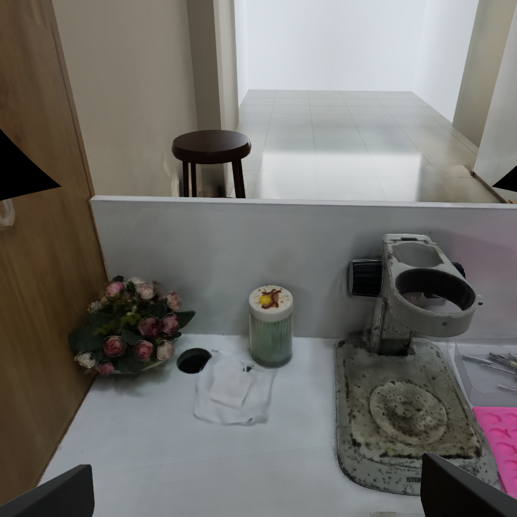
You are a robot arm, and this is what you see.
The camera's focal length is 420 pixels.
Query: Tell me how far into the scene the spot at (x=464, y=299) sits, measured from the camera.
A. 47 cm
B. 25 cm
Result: A.
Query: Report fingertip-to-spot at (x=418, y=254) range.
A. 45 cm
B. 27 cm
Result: A.
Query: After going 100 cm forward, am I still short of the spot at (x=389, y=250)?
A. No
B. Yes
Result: A.
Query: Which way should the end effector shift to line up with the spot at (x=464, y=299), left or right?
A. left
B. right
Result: B.
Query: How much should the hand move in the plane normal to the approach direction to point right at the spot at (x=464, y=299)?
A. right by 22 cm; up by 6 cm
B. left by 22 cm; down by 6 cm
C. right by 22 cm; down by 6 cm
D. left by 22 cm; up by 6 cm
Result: C.
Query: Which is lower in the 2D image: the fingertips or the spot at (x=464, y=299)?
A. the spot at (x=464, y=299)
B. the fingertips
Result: B.
